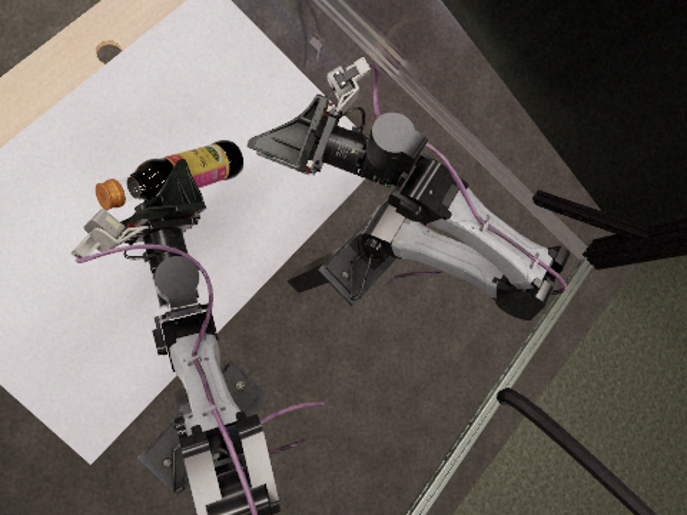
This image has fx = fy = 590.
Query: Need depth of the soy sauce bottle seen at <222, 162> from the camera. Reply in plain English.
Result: Roughly 93.3 centimetres.
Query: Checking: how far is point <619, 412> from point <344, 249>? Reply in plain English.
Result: Around 147.5 centimetres, point to point.
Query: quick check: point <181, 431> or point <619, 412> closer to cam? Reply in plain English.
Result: That would be point <181, 431>.
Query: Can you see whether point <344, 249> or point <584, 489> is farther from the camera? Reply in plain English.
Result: It would be point <584, 489>.
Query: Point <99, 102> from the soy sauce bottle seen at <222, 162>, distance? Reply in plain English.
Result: Around 32.4 centimetres, point to point.
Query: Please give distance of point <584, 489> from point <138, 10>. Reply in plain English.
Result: The distance is about 196.8 centimetres.
